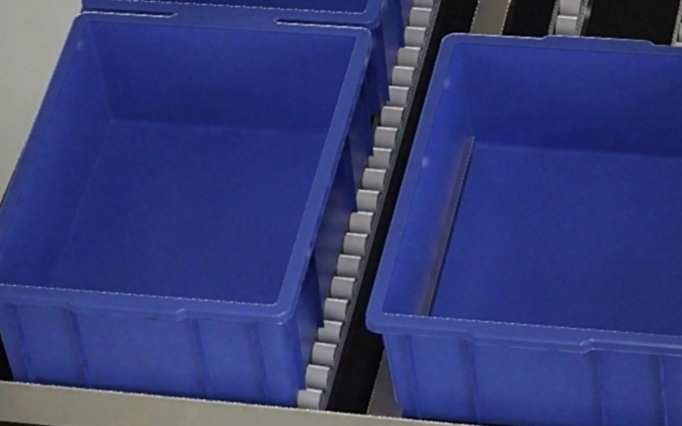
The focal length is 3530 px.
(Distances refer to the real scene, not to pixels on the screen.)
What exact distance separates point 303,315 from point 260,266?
0.170 meters

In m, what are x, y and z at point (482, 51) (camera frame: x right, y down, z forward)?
(0.165, -0.189, 4.129)

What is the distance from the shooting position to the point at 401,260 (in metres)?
3.912

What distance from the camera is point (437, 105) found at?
405.3 centimetres

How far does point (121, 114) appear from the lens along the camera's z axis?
432.5 centimetres

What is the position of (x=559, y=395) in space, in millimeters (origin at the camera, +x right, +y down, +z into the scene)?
(238, 199, 3860)

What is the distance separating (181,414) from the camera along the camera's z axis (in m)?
3.984

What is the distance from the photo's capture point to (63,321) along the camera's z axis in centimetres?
394.3

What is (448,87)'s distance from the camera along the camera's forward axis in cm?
410.4

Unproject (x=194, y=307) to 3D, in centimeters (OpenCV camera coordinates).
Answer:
(-16.0, 10.3, 386.4)

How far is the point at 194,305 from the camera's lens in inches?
152.21

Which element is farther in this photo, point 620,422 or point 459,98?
point 459,98

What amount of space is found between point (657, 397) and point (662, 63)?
45.2cm

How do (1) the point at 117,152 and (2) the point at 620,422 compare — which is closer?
(2) the point at 620,422

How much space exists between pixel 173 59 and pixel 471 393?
0.625 metres

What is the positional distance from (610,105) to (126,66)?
590mm

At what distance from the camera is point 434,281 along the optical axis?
406.1 centimetres

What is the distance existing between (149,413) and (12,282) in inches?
8.53

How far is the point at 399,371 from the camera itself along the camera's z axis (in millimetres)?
3886

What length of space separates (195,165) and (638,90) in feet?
1.799

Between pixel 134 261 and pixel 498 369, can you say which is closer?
pixel 498 369
